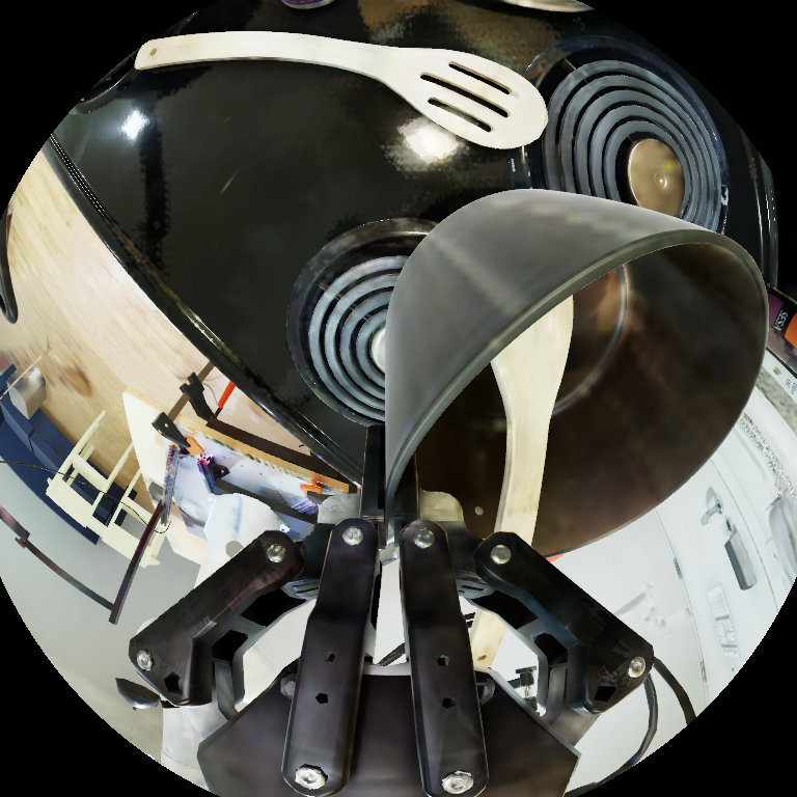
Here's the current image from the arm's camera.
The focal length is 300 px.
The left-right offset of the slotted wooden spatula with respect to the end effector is 2 centimeters to the right.
